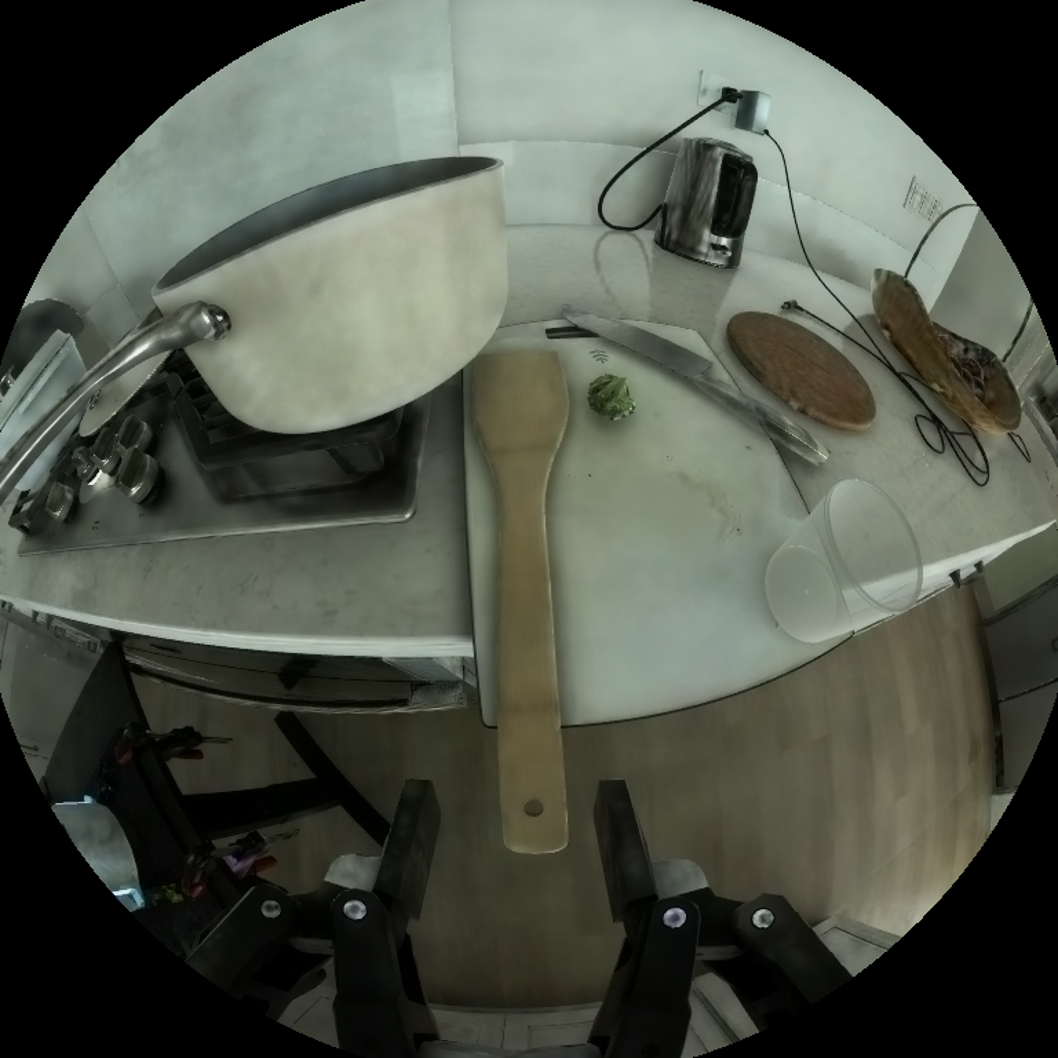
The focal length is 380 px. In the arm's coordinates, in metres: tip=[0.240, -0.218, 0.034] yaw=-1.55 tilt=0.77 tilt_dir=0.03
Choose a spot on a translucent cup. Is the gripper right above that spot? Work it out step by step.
Translucent cup: at (838, 591)
Going straight down, the gripper lands at: (521, 775)
Error right in the picture ≈ 0.131 m
Error up in the picture ≈ 0.058 m
Picture right, in the arm's axes = (cos(yaw), sin(yaw)) = (cos(-1.55), sin(-1.55)) = (0.021, -1.000)
Picture up, in the arm's axes = (-sin(yaw), cos(yaw)) = (1.000, 0.021)
Move = error right × picture right + error up × picture up = 0.131 × (0.021, -1.000) + 0.058 × (1.000, 0.021) = (0.061, -0.130) m
Goal = tip + move = (0.240, -0.218) + (0.061, -0.130) = (0.301, -0.348) m
Distance to move = √(0.061² + (-0.130)²) = 0.144 m
Lined up (within 0.02 m)? 0.144 ≥ 0.02, so no
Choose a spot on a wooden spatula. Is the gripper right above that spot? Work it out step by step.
Wooden spatula: at (518, 423)
Going straight down, the gripper lands at: (521, 775)
Error right in the picture ≈ -0.003 m
Error up in the picture ≈ 0.188 m
Picture right, in the arm's axes = (cos(yaw), sin(yaw)) = (cos(-1.55), sin(-1.55)) = (0.021, -1.000)
Picture up, in the arm's axes = (-sin(yaw), cos(yaw)) = (1.000, 0.021)
Move = error right × picture right + error up × picture up = -0.003 × (0.021, -1.000) + 0.188 × (1.000, 0.021) = (0.188, 0.007) m
Goal = tip + move = (0.240, -0.218) + (0.188, 0.007) = (0.428, -0.211) m
Distance to move = √(0.188² + 0.007²) = 0.188 m
Lined up (within 0.02 m)? 0.188 ≥ 0.02, so no
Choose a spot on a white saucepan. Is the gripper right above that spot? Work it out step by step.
White saucepan: at (423, 266)
Going straight down, the gripper lands at: (521, 775)
Error right in the picture ≈ -0.036 m
Error up in the picture ≈ 0.168 m
Picture right, in the arm's axes = (cos(yaw), sin(yaw)) = (cos(-1.55), sin(-1.55)) = (0.021, -1.000)
Picture up, in the arm's axes = (-sin(yaw), cos(yaw)) = (1.000, 0.021)
Move = error right × picture right + error up × picture up = -0.036 × (0.021, -1.000) + 0.168 × (1.000, 0.021) = (0.167, 0.040) m
Goal = tip + move = (0.240, -0.218) + (0.167, 0.040) = (0.407, -0.178) m
Distance to move = √(0.167² + 0.040²) = 0.172 m
Lined up (within 0.02 m)? 0.172 ≥ 0.02, so no
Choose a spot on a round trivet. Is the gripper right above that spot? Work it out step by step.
Round trivet: at (813, 382)
Going straight down, the gripper lands at: (521, 775)
Error right in the picture ≈ 0.270 m
Error up in the picture ≈ 0.273 m
Picture right, in the arm's axes = (cos(yaw), sin(yaw)) = (cos(-1.55), sin(-1.55)) = (0.021, -1.000)
Picture up, in the arm's axes = (-sin(yaw), cos(yaw)) = (1.000, 0.021)
Move = error right × picture right + error up × picture up = 0.270 × (0.021, -1.000) + 0.273 × (1.000, 0.021) = (0.279, -0.264) m
Goal = tip + move = (0.240, -0.218) + (0.279, -0.264) = (0.519, -0.482) m
Distance to move = √(0.279² + (-0.264)²) = 0.384 m
Lined up (within 0.02 m)? 0.384 ≥ 0.02, so no
